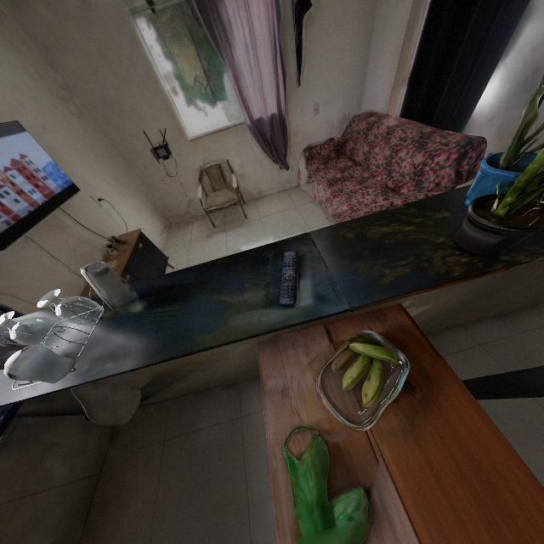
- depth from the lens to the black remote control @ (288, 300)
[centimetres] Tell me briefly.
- Around 47.1 centimetres.
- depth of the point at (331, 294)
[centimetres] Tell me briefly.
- Around 48.1 centimetres.
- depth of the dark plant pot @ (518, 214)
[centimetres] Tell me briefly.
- Around 40.5 centimetres.
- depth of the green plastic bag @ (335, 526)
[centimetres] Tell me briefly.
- Around 36.7 centimetres.
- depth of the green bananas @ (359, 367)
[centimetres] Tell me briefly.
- Around 48.8 centimetres.
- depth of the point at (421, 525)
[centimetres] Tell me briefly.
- Around 36.4 centimetres.
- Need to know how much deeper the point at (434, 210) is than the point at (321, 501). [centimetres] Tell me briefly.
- Around 19.8 centimetres deeper.
